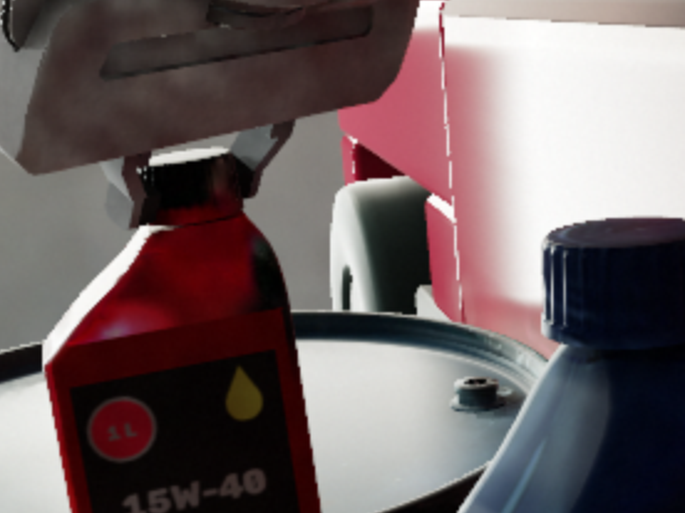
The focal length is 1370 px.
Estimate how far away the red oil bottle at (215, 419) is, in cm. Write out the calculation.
True span ≈ 10.7 cm
Edge pixels: (57, 444), (305, 406)
Span in pixels = sqrt((305 - 57)^2 + (444 - 406)^2) = 251 px
Distance from the camera = focal length * true span / span in pixels = 1370 * 10.7 / 251 = 58.4 cm
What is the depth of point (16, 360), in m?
1.21
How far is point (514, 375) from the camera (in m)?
1.08
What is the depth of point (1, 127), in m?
0.51
